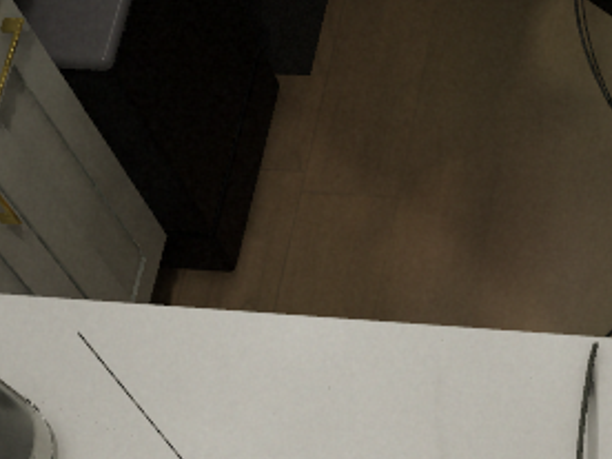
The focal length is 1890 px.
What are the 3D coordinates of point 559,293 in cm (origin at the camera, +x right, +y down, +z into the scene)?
(42.5, 10.8, 314.6)

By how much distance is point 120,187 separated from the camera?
3.002m

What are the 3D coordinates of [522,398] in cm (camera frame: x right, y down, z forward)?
(23.5, 18.3, 204.1)

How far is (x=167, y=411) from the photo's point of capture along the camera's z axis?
2.144m

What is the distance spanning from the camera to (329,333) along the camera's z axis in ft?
7.020

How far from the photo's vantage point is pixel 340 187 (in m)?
3.357

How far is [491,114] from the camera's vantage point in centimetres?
335.3

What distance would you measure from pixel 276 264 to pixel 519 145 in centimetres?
47.7

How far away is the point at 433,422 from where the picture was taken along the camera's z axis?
2.054 m

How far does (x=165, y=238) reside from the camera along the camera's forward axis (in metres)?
3.186

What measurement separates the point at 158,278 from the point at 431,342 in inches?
52.02

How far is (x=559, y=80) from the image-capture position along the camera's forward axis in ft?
10.993

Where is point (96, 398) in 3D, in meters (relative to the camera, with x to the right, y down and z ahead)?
(-0.240, 0.193, 2.175)

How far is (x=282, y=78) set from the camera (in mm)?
3504
